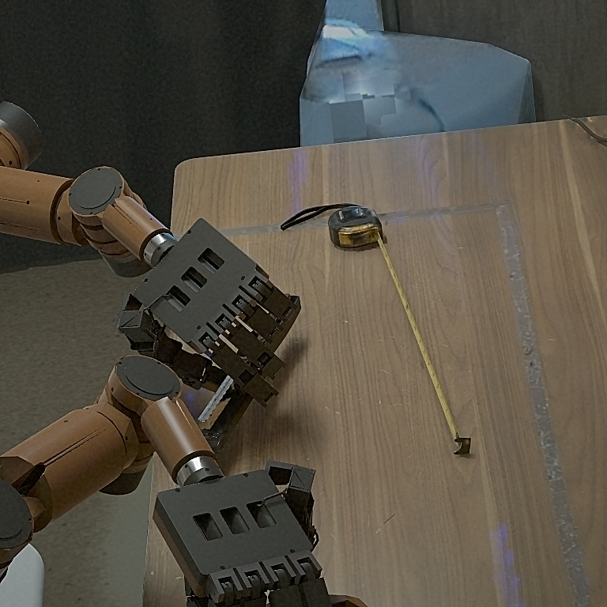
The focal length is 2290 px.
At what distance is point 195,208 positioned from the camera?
3234mm

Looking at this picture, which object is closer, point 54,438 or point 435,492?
point 54,438

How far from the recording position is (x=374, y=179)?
3243 millimetres

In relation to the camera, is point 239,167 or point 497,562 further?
point 239,167

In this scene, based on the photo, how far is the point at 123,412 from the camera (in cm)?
243.8

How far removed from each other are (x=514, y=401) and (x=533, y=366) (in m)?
0.07

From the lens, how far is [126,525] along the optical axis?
4.06 metres

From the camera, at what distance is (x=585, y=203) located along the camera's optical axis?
3.12 metres

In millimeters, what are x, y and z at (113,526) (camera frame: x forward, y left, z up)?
(4057, 336, -395)

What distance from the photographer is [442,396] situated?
277.1 cm

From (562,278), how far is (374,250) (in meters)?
0.27

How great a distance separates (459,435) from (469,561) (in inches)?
9.07

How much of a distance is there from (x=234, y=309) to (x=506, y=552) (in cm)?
42.8

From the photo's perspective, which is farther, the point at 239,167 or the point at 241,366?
the point at 239,167

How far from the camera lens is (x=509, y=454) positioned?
8.800 feet

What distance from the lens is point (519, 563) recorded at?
8.263 feet

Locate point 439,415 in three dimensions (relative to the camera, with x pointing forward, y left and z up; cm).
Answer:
(276.1, -16.3, -13.5)
